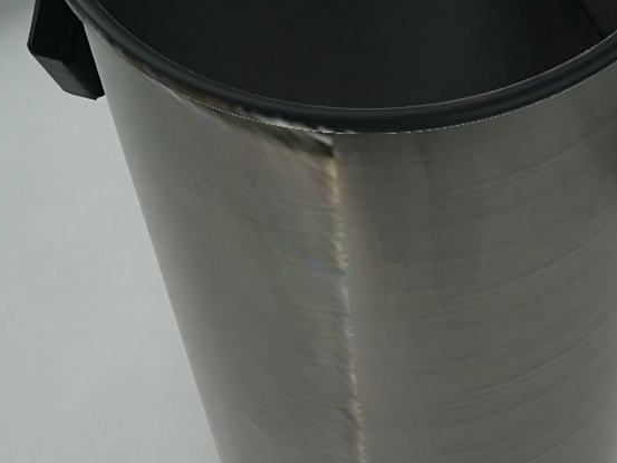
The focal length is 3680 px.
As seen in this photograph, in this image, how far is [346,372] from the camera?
47.8 cm

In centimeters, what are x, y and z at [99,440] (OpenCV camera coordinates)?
(-3.3, 3.3, 58.9)

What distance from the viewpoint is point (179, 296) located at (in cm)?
49.3

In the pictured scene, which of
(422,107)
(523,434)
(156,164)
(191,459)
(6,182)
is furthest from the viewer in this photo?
(6,182)

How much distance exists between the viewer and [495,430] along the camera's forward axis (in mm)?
493

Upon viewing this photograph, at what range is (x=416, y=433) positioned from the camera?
0.49 m

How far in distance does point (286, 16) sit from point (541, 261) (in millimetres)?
76

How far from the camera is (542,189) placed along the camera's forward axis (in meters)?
0.45

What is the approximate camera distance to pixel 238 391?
0.50 m

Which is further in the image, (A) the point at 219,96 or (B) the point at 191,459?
(B) the point at 191,459

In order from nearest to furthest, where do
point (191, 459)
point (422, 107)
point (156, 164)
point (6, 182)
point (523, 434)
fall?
point (422, 107) < point (156, 164) < point (523, 434) < point (191, 459) < point (6, 182)

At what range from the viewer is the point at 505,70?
53.1 centimetres

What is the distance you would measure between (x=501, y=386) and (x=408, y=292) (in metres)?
0.03

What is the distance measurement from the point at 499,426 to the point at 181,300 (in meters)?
0.05

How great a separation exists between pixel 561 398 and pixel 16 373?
0.433 feet

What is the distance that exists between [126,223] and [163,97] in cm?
17.7

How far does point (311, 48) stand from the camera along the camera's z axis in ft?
1.74

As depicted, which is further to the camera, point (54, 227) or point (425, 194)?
point (54, 227)

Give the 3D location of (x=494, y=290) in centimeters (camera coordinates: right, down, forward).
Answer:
(2.3, 0.7, 46.3)

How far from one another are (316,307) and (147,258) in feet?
0.49

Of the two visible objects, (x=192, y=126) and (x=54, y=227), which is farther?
(x=54, y=227)

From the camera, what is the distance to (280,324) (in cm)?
47.3

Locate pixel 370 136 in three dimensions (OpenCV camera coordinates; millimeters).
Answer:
(7, -11, 431)
